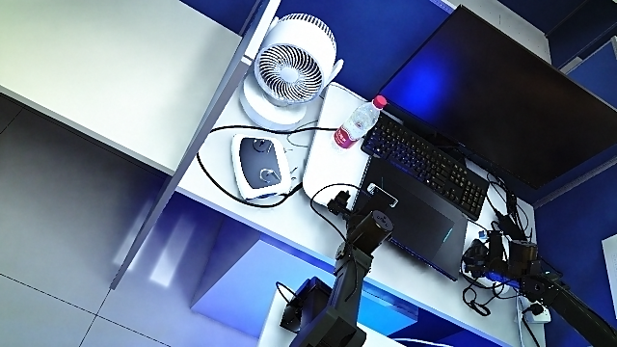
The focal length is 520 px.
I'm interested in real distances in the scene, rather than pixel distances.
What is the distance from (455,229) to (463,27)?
581 millimetres

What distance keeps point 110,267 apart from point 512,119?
4.609 ft

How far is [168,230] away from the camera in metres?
2.008

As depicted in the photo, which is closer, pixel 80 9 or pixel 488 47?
pixel 488 47

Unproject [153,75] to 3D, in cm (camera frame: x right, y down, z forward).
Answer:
(-41.2, -26.1, 138.9)

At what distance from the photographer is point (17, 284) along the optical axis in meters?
1.665

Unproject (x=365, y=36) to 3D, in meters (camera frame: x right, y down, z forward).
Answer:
(0.169, -0.406, 1.540)

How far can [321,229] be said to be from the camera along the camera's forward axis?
1399 millimetres

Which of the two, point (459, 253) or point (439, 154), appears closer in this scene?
point (459, 253)

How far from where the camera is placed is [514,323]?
157.4 centimetres

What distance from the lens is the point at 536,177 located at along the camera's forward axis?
1605 mm

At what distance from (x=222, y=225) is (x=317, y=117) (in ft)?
2.445

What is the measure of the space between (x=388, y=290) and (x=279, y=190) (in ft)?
1.366

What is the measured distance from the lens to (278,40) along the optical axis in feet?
4.230

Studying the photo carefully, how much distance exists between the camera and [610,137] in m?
1.426

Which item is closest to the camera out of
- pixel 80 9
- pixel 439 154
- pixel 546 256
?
pixel 80 9

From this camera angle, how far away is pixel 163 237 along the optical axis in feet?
6.511
